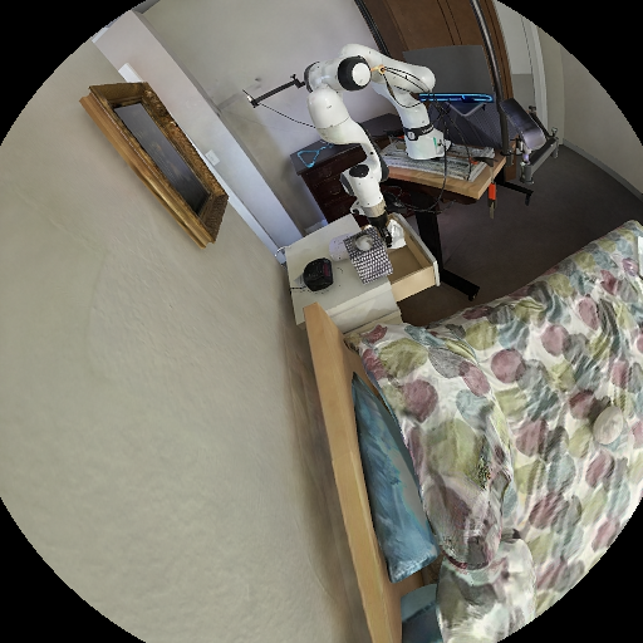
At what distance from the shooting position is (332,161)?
1345mm

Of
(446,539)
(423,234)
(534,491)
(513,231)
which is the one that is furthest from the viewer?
(513,231)

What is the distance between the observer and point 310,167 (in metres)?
1.350

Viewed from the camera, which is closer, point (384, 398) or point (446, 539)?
point (446, 539)

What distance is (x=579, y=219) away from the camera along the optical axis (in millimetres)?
1123

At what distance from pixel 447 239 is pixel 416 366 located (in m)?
1.367

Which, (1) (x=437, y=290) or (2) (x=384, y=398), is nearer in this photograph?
(2) (x=384, y=398)

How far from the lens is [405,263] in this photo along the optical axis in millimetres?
1037

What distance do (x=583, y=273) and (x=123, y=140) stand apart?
159.6 cm

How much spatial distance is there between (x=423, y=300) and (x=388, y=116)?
140.5 centimetres

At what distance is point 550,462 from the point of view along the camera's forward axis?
0.480 metres

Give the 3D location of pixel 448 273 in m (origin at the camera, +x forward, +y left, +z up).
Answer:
(1.314, -0.737, 0.279)

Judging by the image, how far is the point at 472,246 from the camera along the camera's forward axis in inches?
58.24

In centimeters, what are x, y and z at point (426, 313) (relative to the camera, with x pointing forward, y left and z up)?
(141.5, -62.4, 4.9)

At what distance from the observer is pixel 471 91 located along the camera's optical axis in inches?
24.39

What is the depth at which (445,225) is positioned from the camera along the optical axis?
1670 mm

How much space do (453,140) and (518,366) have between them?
1.013 metres

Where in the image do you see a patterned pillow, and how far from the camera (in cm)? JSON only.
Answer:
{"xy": [427, 371], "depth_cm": 62.4}
